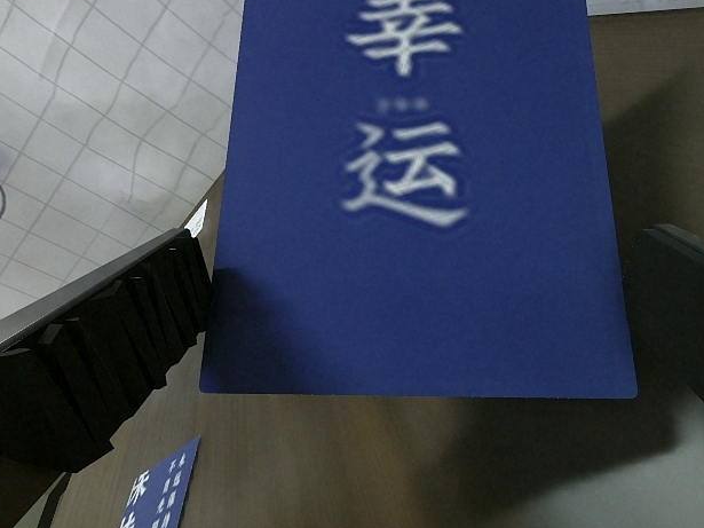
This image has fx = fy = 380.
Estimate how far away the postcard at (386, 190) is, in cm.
9.1
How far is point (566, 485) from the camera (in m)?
0.100
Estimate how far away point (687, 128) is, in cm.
12.6
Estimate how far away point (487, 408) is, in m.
0.126
